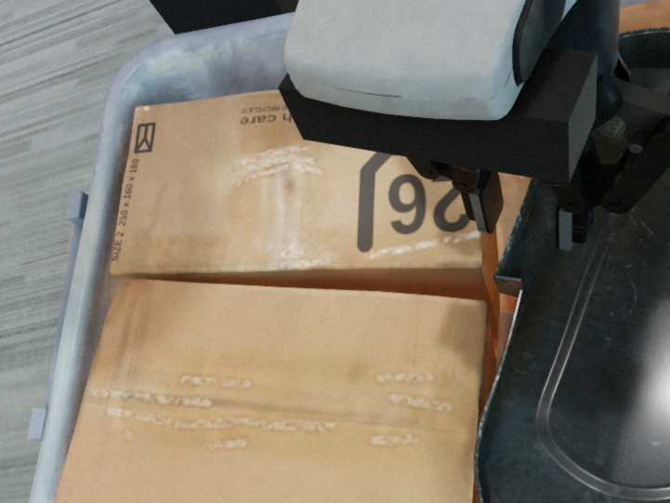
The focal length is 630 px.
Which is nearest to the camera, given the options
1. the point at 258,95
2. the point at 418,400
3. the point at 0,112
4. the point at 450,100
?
the point at 450,100

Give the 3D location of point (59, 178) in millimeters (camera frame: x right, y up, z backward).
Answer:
(-551, 145, -1237)

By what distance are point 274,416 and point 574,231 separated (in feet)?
0.641

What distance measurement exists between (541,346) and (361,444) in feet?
0.365

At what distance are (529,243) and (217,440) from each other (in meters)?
0.215

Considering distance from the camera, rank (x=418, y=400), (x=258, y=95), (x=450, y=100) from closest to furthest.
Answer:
1. (x=450, y=100)
2. (x=418, y=400)
3. (x=258, y=95)

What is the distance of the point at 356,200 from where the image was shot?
424 millimetres

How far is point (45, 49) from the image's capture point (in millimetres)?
1389

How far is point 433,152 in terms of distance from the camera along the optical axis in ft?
0.648

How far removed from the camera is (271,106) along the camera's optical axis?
0.474 metres

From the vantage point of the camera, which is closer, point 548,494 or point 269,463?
point 548,494

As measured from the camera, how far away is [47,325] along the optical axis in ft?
3.665

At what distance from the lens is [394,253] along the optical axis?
1.332ft

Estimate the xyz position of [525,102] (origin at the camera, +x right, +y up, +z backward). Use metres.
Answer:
(0.050, 0.039, -0.170)

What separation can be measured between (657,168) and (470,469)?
177 mm

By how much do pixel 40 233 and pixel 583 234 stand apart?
1.120 meters

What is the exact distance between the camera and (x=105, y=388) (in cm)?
41.3

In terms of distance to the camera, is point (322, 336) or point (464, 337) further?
point (322, 336)

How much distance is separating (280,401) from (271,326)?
0.047 m

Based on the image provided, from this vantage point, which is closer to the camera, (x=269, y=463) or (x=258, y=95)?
(x=269, y=463)

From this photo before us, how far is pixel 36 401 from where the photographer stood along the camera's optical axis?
106.7 centimetres

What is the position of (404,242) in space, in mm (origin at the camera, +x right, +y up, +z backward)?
(44, 6, -407)

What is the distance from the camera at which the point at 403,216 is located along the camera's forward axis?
412 mm
